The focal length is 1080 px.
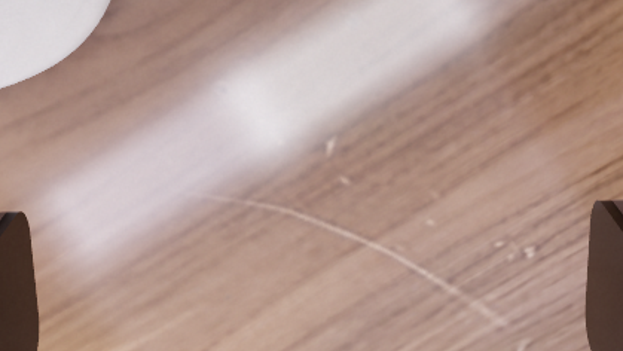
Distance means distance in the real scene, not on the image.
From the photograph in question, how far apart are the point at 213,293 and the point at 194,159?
0.151 ft

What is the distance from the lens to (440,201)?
1.127ft

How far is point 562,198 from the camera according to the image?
0.343 metres

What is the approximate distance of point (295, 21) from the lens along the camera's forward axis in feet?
1.066

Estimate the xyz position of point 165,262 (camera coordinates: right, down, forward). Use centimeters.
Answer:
(-4.7, 2.8, 35.0)

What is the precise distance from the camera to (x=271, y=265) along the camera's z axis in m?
0.350

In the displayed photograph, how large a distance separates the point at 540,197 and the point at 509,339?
2.00 inches

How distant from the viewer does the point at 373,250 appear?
34.9 cm

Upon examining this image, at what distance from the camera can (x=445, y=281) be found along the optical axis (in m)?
0.352

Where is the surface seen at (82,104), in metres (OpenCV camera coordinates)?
(-0.070, -0.022, 0.333)

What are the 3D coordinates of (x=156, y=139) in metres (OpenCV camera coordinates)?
(-0.048, -0.011, 0.337)

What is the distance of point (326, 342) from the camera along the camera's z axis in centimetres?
35.9

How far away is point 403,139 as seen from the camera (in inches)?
13.26

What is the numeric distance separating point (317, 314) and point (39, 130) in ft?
0.350

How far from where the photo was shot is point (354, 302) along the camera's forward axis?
0.355 meters
